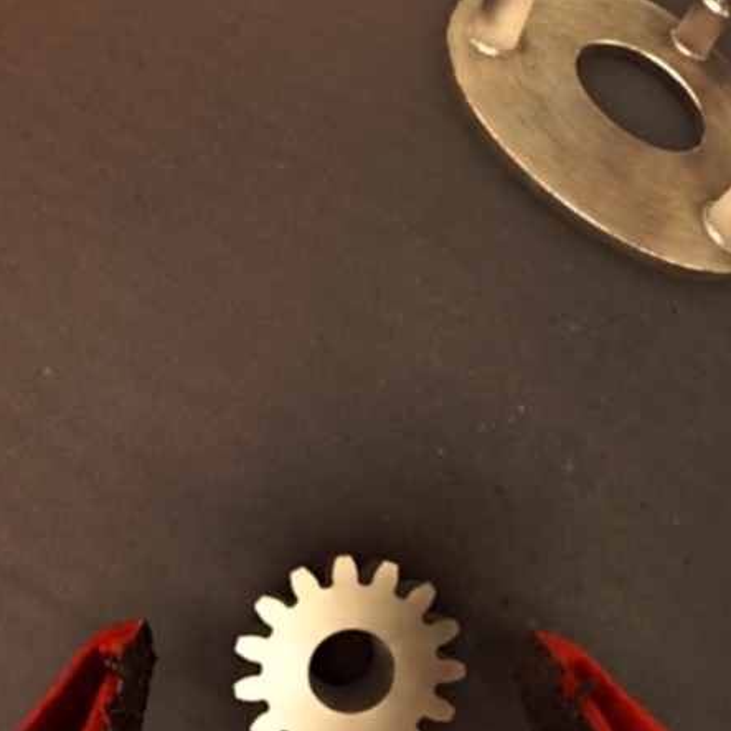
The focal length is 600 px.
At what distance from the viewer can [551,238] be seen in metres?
0.161

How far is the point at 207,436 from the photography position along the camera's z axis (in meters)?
0.131

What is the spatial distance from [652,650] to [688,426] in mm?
60

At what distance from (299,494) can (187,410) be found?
0.032m

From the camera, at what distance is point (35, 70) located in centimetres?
16.5

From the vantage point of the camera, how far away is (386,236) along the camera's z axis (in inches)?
6.07

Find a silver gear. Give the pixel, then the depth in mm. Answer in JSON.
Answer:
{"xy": [395, 716], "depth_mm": 94}

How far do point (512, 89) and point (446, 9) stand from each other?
51 millimetres

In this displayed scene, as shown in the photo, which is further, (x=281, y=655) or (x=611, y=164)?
(x=611, y=164)

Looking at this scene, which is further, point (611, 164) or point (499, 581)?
point (611, 164)

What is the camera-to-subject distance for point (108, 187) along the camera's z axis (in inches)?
5.93

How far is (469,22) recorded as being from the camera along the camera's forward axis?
179 mm

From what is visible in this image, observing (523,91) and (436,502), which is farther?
(523,91)

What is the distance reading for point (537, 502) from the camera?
0.446ft

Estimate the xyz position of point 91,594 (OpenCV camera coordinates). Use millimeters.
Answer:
(-60, 50, 116)

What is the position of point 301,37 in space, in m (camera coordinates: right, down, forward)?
(-0.018, -0.108, 0.178)

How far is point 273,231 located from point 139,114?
60 millimetres

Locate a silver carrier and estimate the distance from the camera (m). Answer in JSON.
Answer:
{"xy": [580, 159], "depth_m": 0.163}

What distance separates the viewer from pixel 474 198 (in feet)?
0.532
